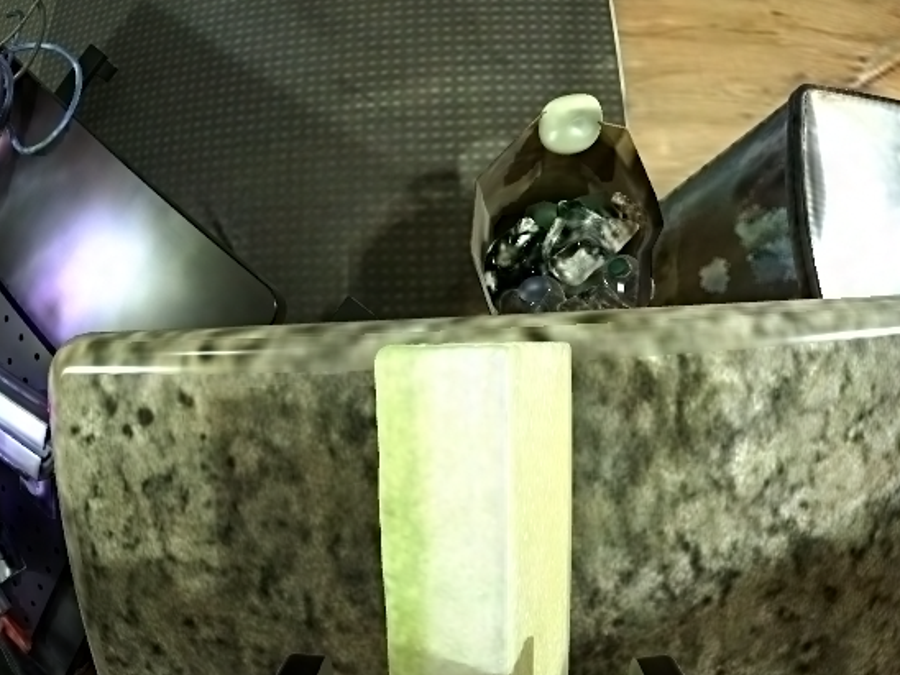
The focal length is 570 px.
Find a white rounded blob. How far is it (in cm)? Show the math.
Pixel: (565, 115)
Edges: (538, 123), (599, 123)
Size in the image = 599 - 538 = 61 px
Physical size: about 8.5 cm
Distance = focal length * physical size / size in the image = 570 * 8.5 / 61 = 79.4 cm
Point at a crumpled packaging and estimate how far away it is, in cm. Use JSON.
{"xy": [570, 270], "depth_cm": 77.6}
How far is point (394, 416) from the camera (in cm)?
8.6
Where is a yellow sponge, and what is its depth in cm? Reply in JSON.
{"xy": [452, 672], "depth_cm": 8.0}
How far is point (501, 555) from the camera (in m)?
0.079
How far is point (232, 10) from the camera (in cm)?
116.6
